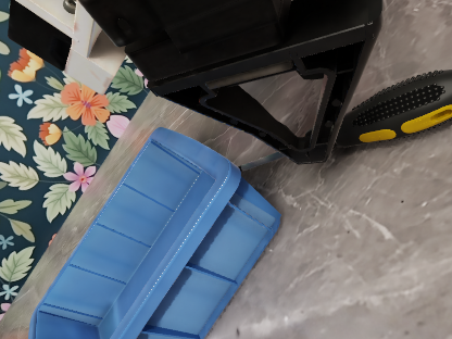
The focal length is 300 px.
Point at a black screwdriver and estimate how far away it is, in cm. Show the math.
Position in the image: (421, 105)
Edges: (393, 84), (413, 135)
Size in pixels = √((413 - 393)² + (135 - 84)²) = 55 px
Real size ≈ 2.7 cm
Depth = focal length × real size / size in pixels = 300 × 2.7 / 55 = 14.7 cm
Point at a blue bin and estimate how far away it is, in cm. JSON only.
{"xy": [157, 230], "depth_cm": 28.0}
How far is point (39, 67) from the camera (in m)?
0.499
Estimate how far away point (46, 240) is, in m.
0.581
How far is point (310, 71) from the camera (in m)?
0.079
